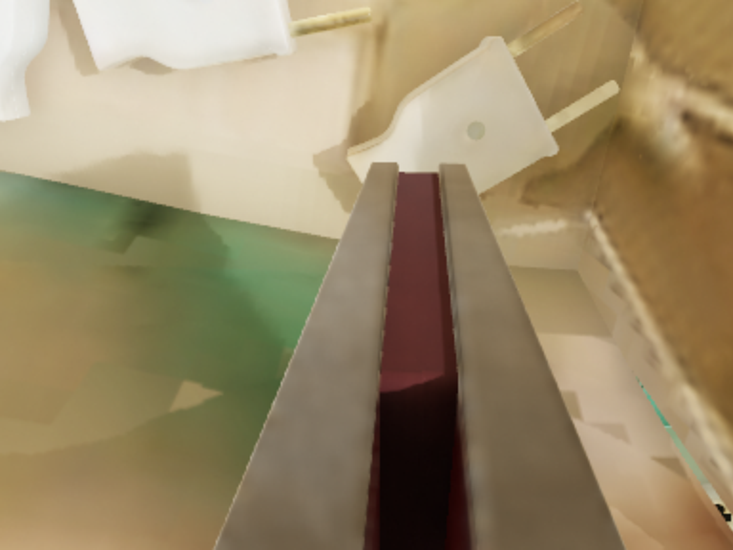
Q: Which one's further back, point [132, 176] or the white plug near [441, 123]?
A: point [132, 176]
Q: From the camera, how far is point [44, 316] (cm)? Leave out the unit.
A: 11.3
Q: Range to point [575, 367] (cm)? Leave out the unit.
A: 13.0
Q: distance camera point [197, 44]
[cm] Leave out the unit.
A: 12.3
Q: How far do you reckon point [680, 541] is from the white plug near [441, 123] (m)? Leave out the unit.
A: 0.092
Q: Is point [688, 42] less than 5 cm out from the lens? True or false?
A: false
